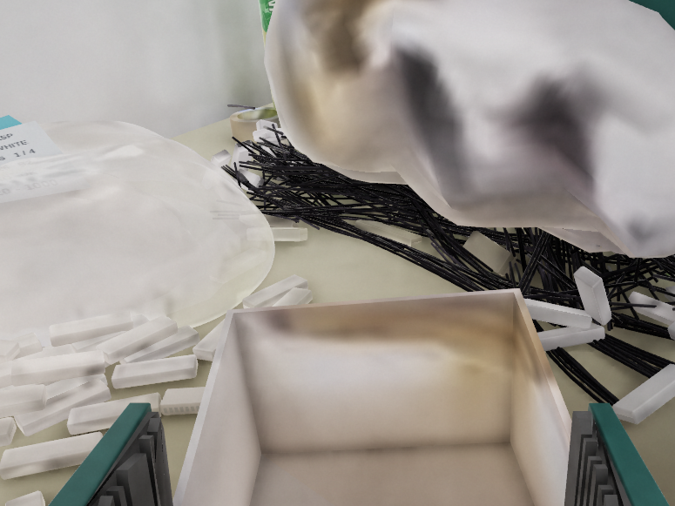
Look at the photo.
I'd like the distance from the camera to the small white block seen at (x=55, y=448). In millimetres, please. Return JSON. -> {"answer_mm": 259}
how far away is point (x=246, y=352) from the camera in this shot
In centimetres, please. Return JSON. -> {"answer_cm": 22.7}
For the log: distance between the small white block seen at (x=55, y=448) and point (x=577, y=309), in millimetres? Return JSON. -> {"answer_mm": 206}
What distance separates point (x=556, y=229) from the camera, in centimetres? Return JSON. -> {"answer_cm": 14.6}
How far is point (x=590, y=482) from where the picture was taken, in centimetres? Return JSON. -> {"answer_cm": 12.2}
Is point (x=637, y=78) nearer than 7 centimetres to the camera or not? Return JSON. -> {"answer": false}
